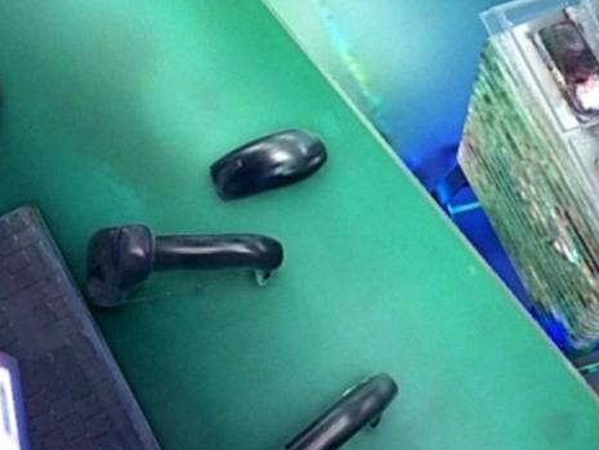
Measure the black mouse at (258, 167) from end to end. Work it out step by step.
Real size ≈ 11.5 cm
Edge pixels: (212, 183), (325, 145)
Size in pixels = sqrt((325 - 212)^2 + (183 - 145)^2) = 119 px
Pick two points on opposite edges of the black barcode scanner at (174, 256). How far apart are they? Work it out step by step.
Real size ≈ 17.4 cm
Edge pixels: (86, 269), (280, 241)
Size in pixels = sqrt((280 - 86)^2 + (269 - 241)^2) = 196 px
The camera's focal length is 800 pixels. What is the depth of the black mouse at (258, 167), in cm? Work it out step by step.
Distance = focal length * real size / size in pixels = 800 * 11.5 / 119 = 77.3 cm
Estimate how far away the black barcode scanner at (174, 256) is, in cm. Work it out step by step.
Distance = focal length * real size / size in pixels = 800 * 17.4 / 196 = 71.0 cm
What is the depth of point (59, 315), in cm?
73.1
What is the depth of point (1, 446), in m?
0.578
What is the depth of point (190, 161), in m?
0.795
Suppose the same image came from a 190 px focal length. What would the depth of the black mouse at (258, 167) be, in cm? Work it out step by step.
Distance = focal length * real size / size in pixels = 190 * 11.5 / 119 = 18.4 cm
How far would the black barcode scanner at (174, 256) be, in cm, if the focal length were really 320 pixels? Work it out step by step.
Distance = focal length * real size / size in pixels = 320 * 17.4 / 196 = 28.4 cm
